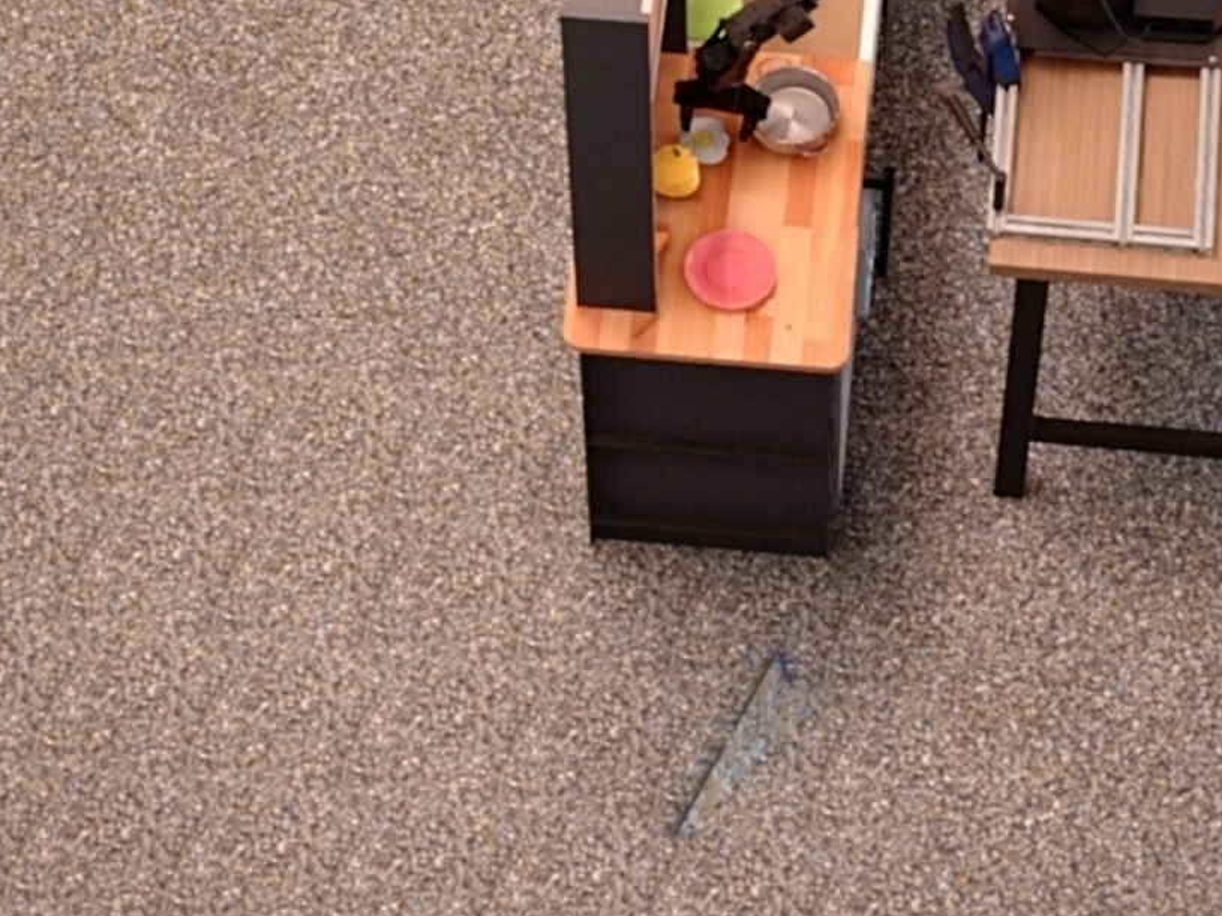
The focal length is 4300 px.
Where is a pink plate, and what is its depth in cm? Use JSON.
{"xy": [741, 263], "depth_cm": 445.1}
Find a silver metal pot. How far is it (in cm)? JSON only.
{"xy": [802, 93], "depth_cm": 456.7}
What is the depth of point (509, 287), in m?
5.069
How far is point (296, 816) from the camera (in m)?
4.703
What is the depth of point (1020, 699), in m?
4.760
